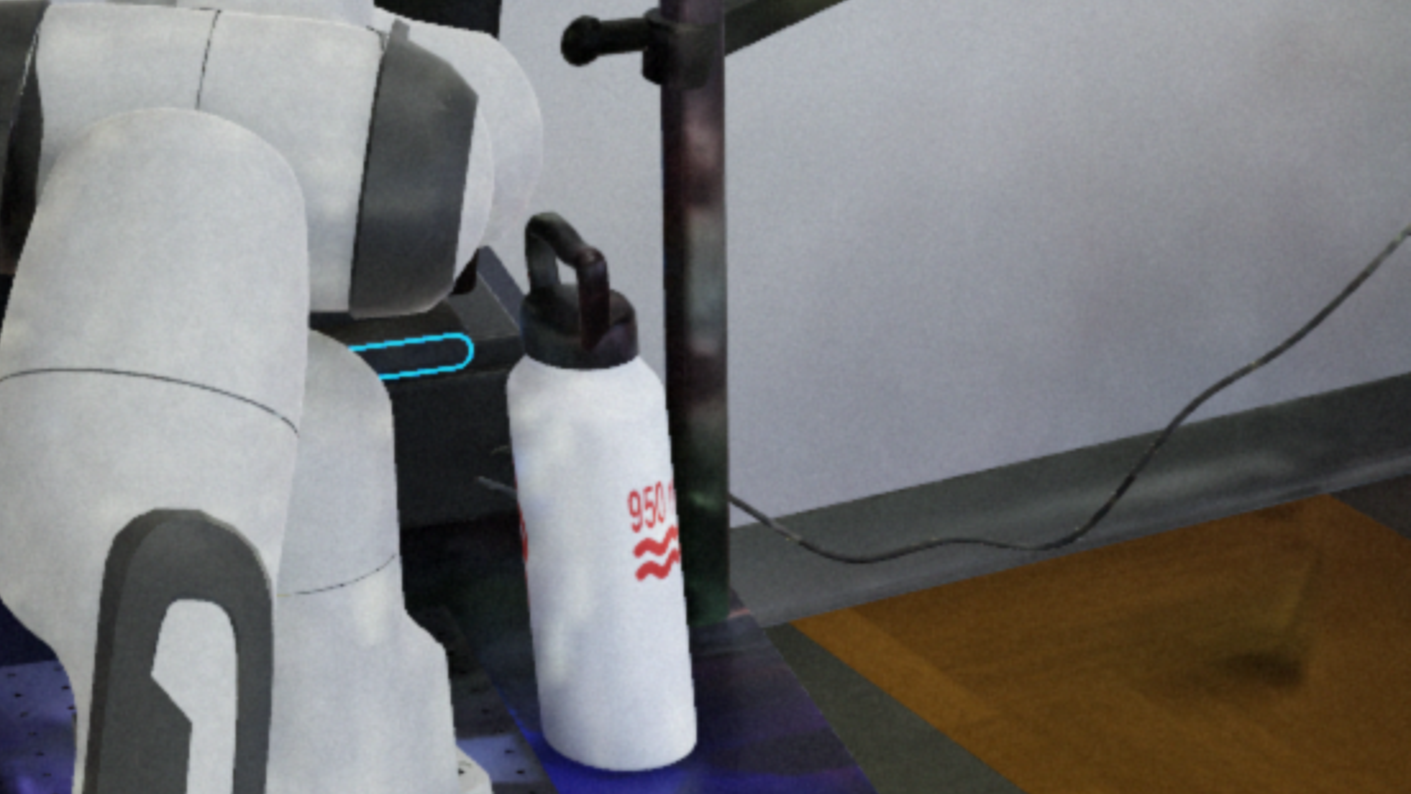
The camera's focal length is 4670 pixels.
Estimate how far from the lens the white water bottle @ x=597, y=472 is. Report lengths in feet. Answer in JSON.
Answer: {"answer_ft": 7.5}
For the white water bottle @ x=597, y=472, is its width over 0.4 ft? Answer in JSON.
Answer: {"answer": false}
